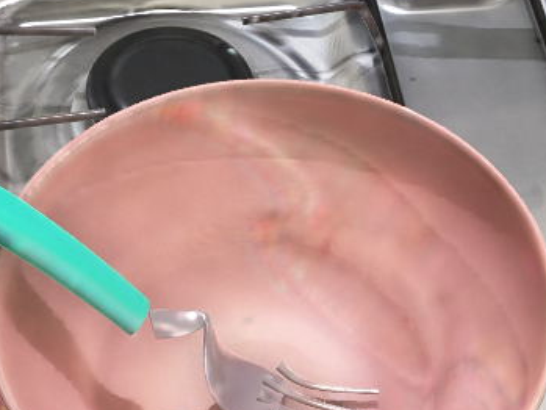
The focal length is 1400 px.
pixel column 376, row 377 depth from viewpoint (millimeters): 445
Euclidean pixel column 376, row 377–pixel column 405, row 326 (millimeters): 19
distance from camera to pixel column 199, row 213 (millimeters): 450
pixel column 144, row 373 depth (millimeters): 441
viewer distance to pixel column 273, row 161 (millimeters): 451
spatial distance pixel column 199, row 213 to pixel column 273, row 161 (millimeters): 29
